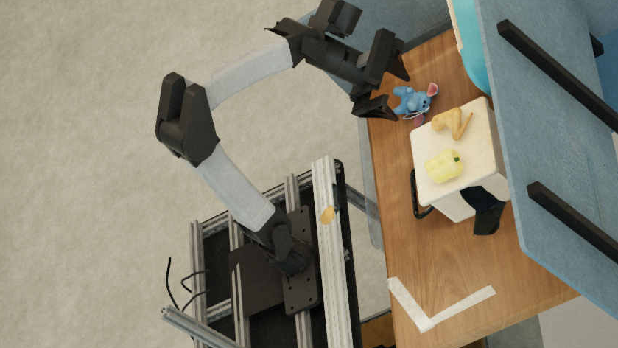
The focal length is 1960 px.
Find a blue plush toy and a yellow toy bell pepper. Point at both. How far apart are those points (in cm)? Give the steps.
Blue plush toy: pixel (422, 99), depth: about 339.7 cm
Yellow toy bell pepper: pixel (444, 168), depth: about 313.5 cm
Difference across the image: about 10.3 cm
Depth difference = 339.7 - 313.5 = 26.2 cm
Distance = sqrt(difference across the image^2 + depth difference^2) = sqrt(10.3^2 + 26.2^2) = 28.2 cm
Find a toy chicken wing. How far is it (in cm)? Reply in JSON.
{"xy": [442, 118], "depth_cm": 321.0}
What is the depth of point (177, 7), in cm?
507.4
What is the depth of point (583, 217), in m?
2.955
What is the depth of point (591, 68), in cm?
334.2
